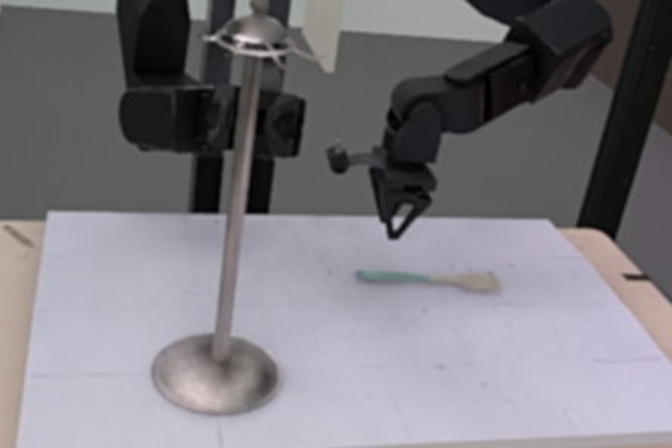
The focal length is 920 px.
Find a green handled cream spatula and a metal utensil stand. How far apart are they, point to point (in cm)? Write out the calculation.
Green handled cream spatula: at (468, 282), depth: about 128.9 cm
Metal utensil stand: at (232, 382), depth: about 100.1 cm
Difference in the image plane: about 30.4 cm
Depth difference = 128.9 - 100.1 = 28.8 cm
Straight-line distance = sqrt(difference in the image plane^2 + depth difference^2) = sqrt(30.4^2 + 28.8^2) = 41.9 cm
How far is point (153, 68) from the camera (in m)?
1.343
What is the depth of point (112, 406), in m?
0.965
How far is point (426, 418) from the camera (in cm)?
102.1
